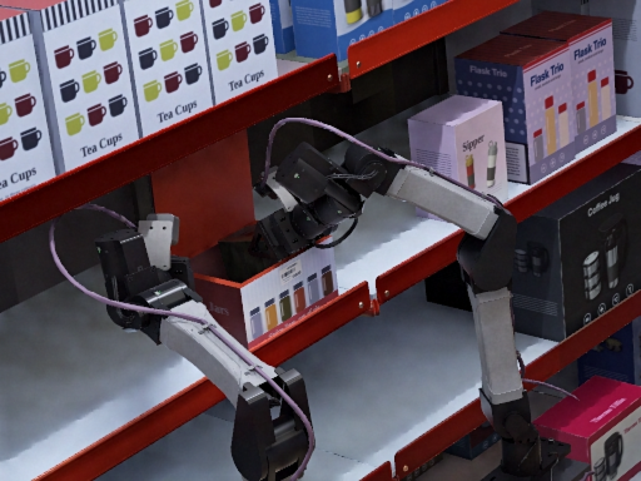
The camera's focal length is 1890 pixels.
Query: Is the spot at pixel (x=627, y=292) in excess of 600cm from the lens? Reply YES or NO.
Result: NO
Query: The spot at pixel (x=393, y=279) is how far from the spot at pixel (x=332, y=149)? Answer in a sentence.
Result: That's roughly 68cm.
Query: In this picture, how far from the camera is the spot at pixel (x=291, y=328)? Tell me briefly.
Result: About 288cm.
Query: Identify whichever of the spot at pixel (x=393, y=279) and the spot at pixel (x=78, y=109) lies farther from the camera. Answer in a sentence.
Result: It's the spot at pixel (x=393, y=279).
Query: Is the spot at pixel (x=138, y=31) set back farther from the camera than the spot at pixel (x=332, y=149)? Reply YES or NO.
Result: NO
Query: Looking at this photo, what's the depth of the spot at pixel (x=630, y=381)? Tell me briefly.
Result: Estimated at 392cm.
